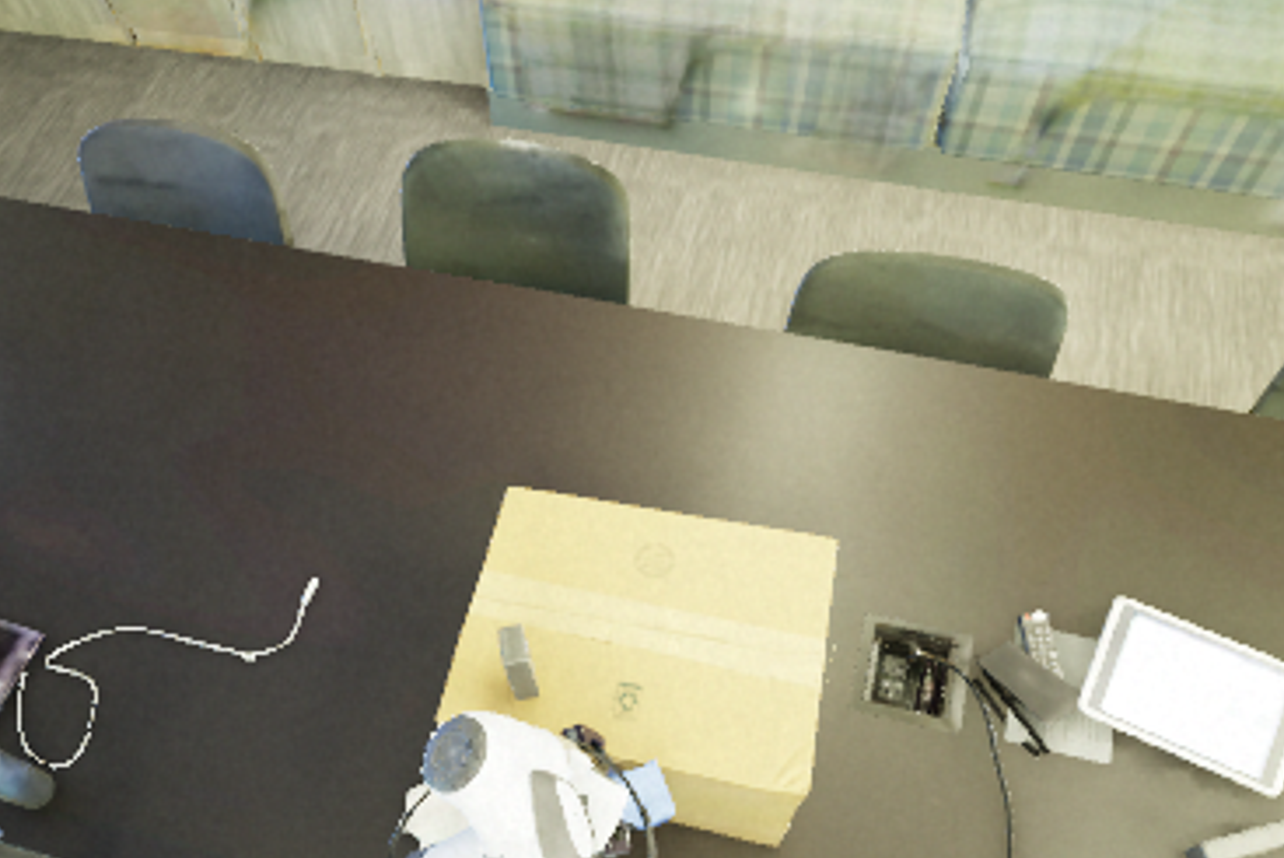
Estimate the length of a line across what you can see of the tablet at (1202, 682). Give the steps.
True span: about 17.9 cm
Edge pixels: (1174, 752), (1221, 637)
Span in the image = sqrt((1221 - 1174)^2 + (752 - 637)^2) = 124 px
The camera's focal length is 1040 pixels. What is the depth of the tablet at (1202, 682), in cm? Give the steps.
Depth = focal length * true span / span in the image = 1040 * 17.9 / 124 = 150.1 cm
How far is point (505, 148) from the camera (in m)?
2.10
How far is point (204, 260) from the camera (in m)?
2.11
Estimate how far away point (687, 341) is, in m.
1.91
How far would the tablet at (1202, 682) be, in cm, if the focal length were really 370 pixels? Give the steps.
Depth = focal length * true span / span in the image = 370 * 17.9 / 124 = 53.4 cm
